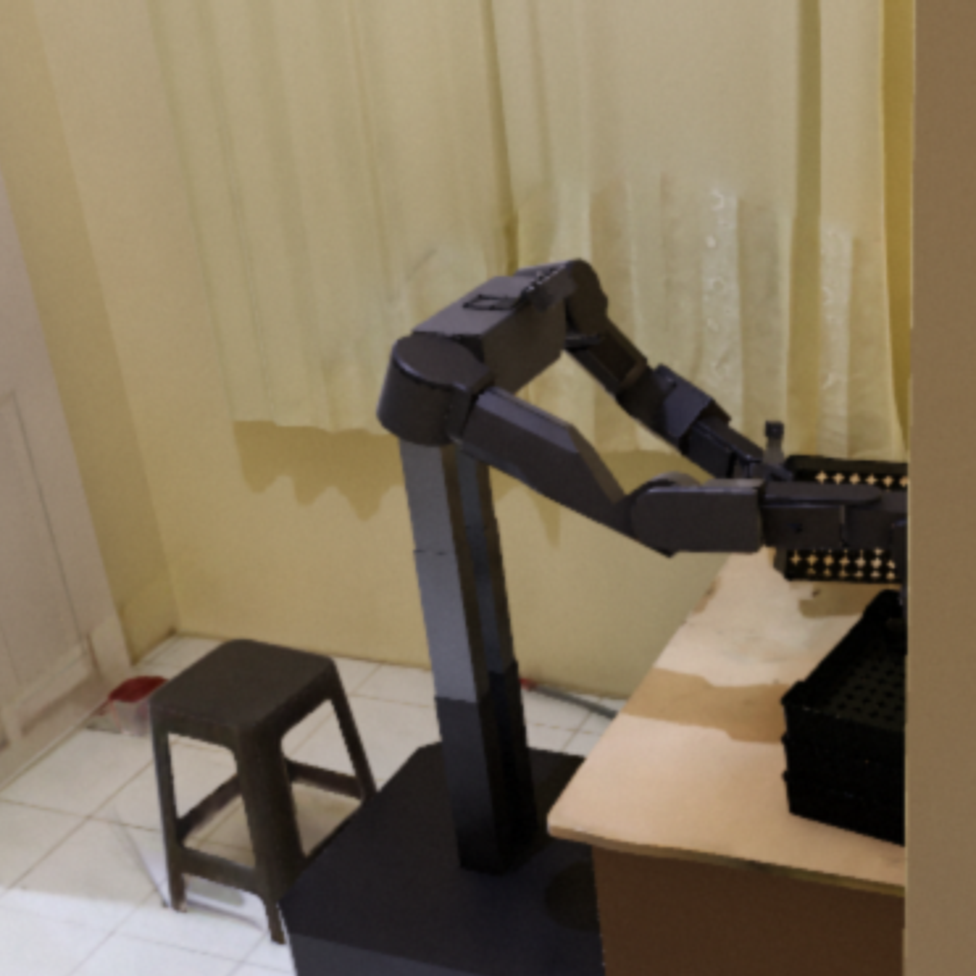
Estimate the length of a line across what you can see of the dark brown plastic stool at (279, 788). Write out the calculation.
Real size: about 39.8 cm
Endpoints: (157, 803), (372, 778)
Apparent size = sqrt((372 - 157)^2 + (803 - 778)^2) = 216 px
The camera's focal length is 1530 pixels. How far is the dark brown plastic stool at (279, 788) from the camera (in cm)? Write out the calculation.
Depth = focal length * real size / apparent size = 1530 * 39.8 / 216 = 281.9 cm
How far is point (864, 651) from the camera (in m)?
2.08
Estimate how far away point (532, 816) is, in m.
2.71
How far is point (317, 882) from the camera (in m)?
2.64
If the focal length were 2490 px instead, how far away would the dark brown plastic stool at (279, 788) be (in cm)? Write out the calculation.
Depth = focal length * real size / apparent size = 2490 * 39.8 / 216 = 458.8 cm
